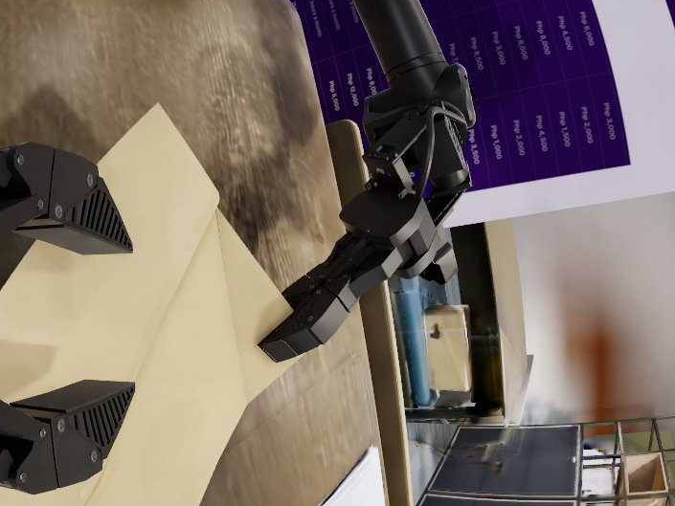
The spot at pixel column 367, row 277 is it farther from camera than the spot at pixel column 157, row 274? (yes/no)
yes
Guess how far the spot at pixel column 602, row 145 is from the lens. Measure in cm.
It's about 71 centimeters away.
am i right that the spot at pixel column 534, row 123 is further from camera than the spot at pixel column 361, row 286
(yes/no)
yes
please estimate depth for the spot at pixel column 213, row 451
Measure in cm.
It's 33 centimeters away.
Tell me the distance from the viewpoint to the spot at pixel column 30, row 17. Measure in cm.
Looks like 22 centimeters.
Find the real distance, not the image one, between the spot at pixel column 361, row 286 and the spot at pixel column 30, row 17. Measure in cm.
~34 centimeters
What's the 3D distance the spot at pixel column 213, row 451 to the spot at pixel column 367, row 277 in cm?
Roughly 20 centimeters in a straight line.
